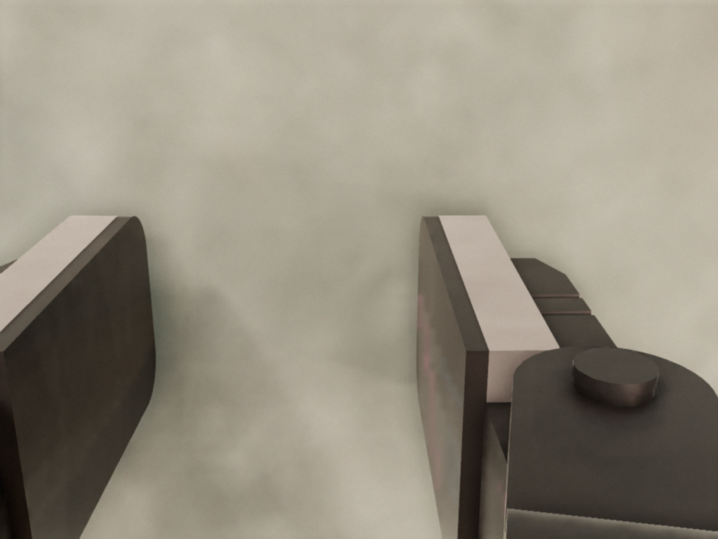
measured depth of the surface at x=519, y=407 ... 0.050 meters
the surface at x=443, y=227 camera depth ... 0.087 meters
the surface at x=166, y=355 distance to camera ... 0.102 meters
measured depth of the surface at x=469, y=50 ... 0.101 meters
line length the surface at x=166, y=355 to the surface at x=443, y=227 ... 0.038 meters
